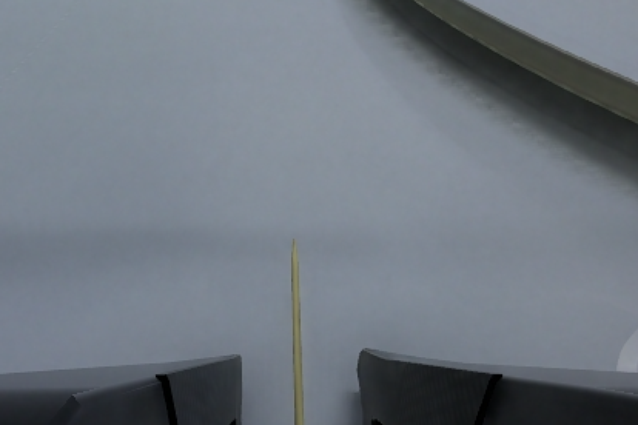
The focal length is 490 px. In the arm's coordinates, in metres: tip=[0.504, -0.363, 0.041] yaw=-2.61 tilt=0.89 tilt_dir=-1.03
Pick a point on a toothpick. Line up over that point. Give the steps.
Toothpick: pixel (296, 270)
Going straight down, the gripper lands at: (299, 391)
Gap right in the image ≈ 0.000 m
Gap up in the image ≈ 0.030 m
Image right, in the arm's axes = (cos(yaw), sin(yaw)) = (cos(-2.61), sin(-2.61)) = (-0.862, -0.507)
Image up, in the arm's axes = (-sin(yaw), cos(yaw)) = (0.507, -0.862)
Move = gap right × image right + gap up × image up = 0.000 × (-0.862, -0.507) + 0.030 × (0.507, -0.862) = (0.015, -0.026) m
Goal = tip + move = (0.504, -0.363) + (0.015, -0.026) = (0.519, -0.389) m
Length of the move = √(0.015² + (-0.026)²) = 0.030 m
Lined up already (within 0.02 m)? 0.030 ≥ 0.02, so no
